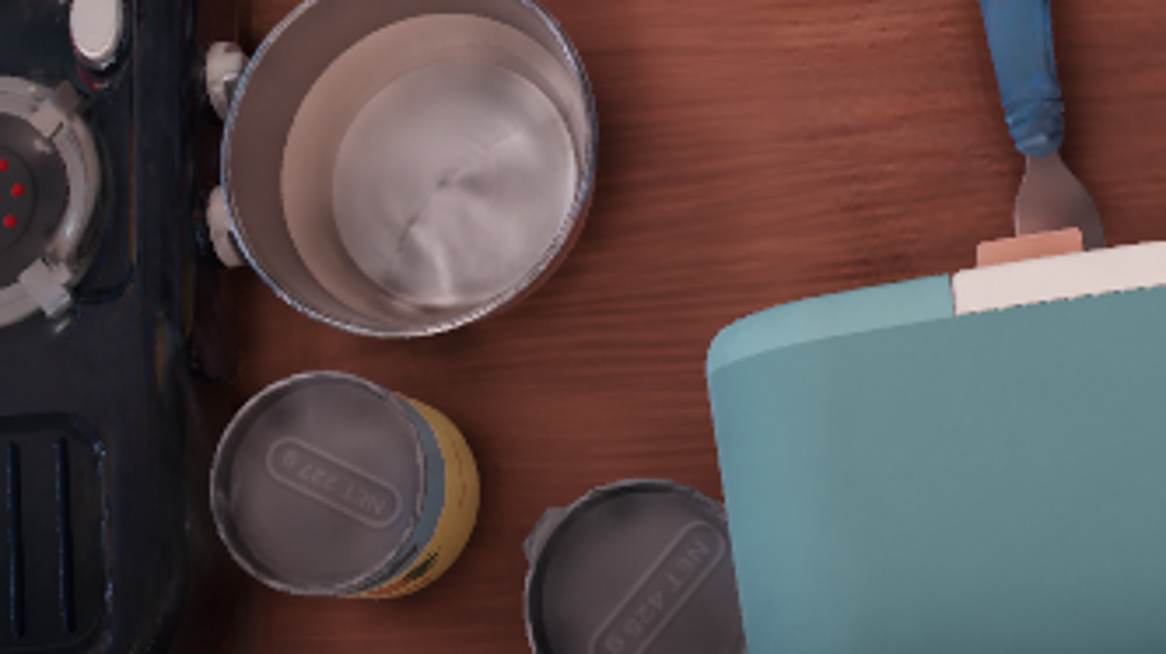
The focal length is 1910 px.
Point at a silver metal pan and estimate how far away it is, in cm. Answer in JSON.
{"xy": [477, 190], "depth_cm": 62.7}
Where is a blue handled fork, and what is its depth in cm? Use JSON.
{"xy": [1041, 120], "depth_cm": 59.1}
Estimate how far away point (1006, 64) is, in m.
0.594
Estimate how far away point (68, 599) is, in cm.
57.7
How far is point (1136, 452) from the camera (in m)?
0.433
